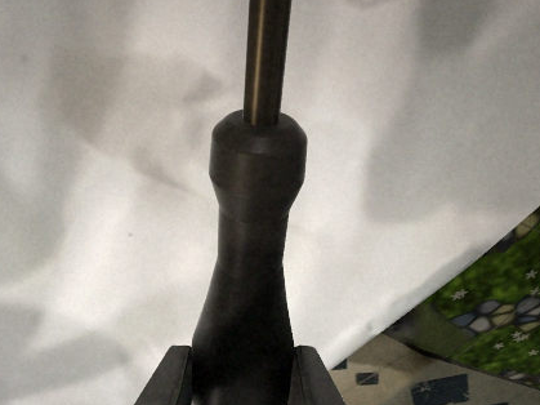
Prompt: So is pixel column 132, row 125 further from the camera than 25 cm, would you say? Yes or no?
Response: no

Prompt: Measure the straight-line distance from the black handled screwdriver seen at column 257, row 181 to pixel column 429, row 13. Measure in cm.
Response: 9.5 cm

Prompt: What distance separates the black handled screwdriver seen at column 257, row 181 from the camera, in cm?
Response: 6.2 cm

